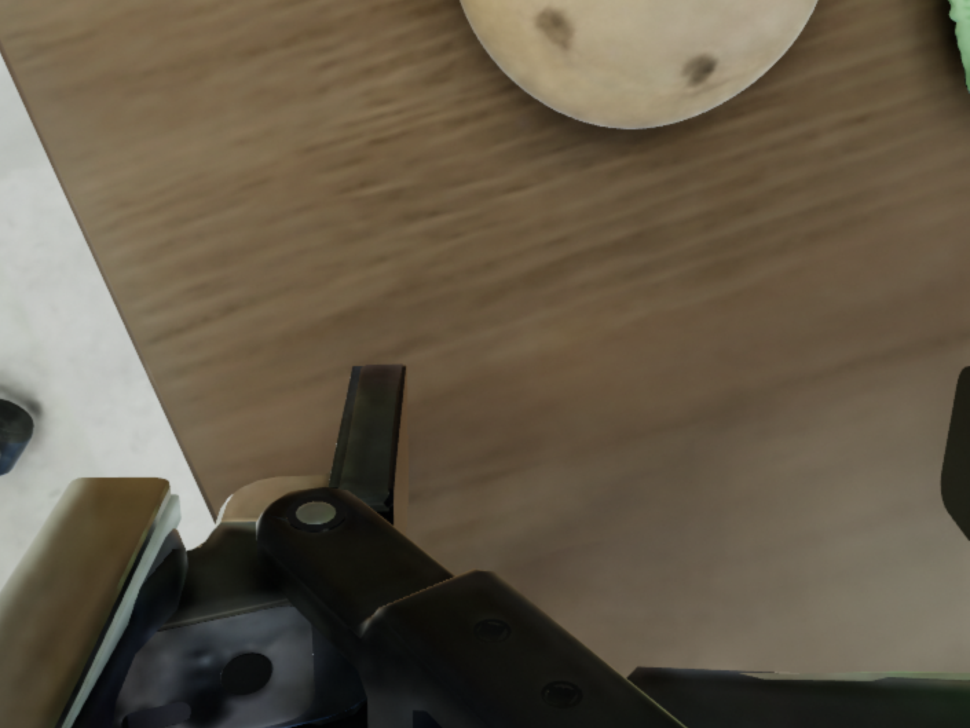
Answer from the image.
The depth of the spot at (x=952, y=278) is 20 centimeters.
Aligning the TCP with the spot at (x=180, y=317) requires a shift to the left.
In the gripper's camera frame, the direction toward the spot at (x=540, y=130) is up.
